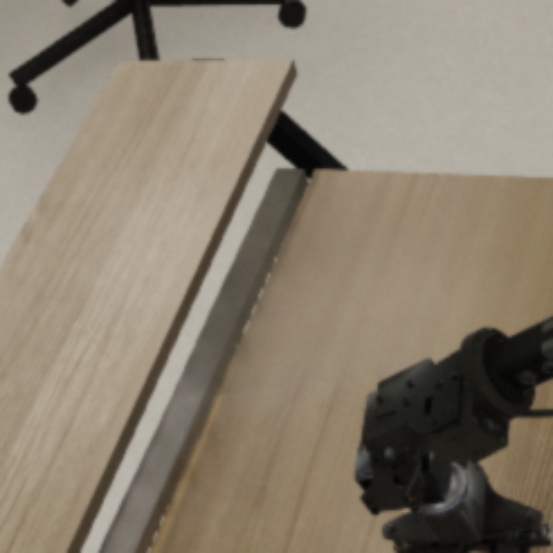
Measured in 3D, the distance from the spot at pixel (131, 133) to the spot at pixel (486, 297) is 34.2 centimetres.
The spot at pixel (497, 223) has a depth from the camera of 112.7 centimetres.
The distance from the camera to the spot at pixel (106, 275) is 101.2 centimetres.
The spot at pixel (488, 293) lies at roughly 107.5 centimetres from the camera.
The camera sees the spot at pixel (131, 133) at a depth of 112.8 centimetres.
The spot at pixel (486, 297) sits 107.3 centimetres from the camera.
